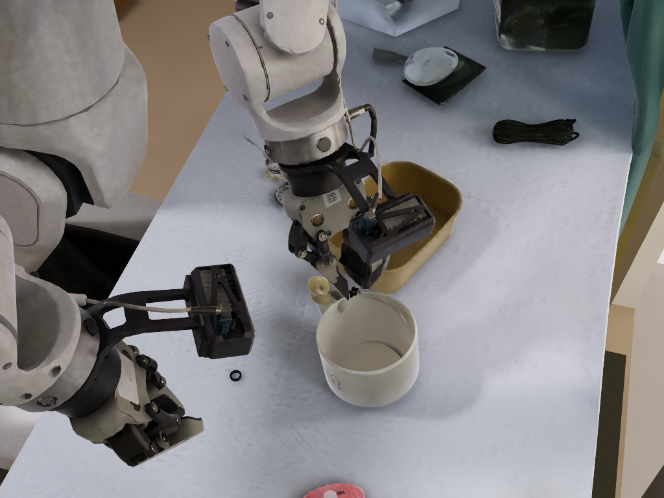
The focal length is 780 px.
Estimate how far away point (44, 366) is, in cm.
46.8
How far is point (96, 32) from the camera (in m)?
0.881
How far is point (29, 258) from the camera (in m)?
1.124
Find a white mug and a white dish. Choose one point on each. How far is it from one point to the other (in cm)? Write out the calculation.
White mug: at (367, 357), depth ≈ 88.3 cm
White dish: at (430, 65), depth ≈ 113.9 cm
Difference in the image plane ≈ 40.4 cm
Depth difference = 113.9 - 88.3 = 25.6 cm
Distance = sqrt(difference in the image plane^2 + depth difference^2) = sqrt(40.4^2 + 25.6^2) = 47.8 cm
